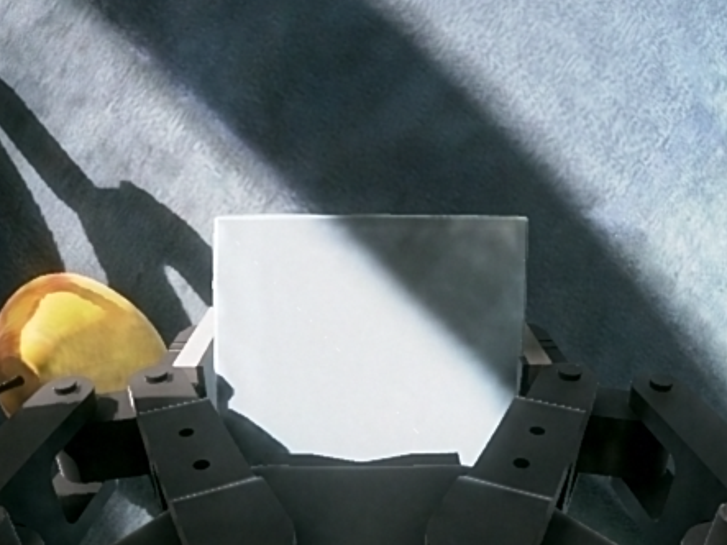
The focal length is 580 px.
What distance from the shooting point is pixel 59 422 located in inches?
3.59

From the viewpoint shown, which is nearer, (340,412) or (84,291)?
(340,412)

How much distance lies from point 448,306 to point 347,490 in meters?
0.05

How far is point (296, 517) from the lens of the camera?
0.07 meters

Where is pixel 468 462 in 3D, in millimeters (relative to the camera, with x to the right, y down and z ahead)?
(23, 42, 122)

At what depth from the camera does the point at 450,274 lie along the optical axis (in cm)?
11.8

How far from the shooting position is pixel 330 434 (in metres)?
0.12

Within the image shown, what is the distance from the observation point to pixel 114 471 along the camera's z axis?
105 millimetres

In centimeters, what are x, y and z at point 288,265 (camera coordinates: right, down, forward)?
(-1.5, -0.2, 11.7)

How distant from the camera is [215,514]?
6.1cm

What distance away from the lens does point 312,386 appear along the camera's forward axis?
120 millimetres

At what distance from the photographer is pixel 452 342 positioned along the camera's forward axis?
11.9 cm

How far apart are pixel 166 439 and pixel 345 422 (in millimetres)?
48

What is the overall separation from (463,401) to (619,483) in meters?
0.04

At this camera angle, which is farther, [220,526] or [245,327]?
[245,327]

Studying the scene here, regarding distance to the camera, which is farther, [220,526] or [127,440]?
[127,440]

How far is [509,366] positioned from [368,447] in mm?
35

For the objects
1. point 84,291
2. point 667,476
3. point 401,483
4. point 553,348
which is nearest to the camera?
point 401,483

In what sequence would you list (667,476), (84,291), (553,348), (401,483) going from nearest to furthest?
(401,483) → (667,476) → (553,348) → (84,291)

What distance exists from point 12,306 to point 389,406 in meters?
0.13

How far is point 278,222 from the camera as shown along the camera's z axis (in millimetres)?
117

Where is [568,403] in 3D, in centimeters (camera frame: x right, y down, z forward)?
(3.7, 2.3, 9.8)
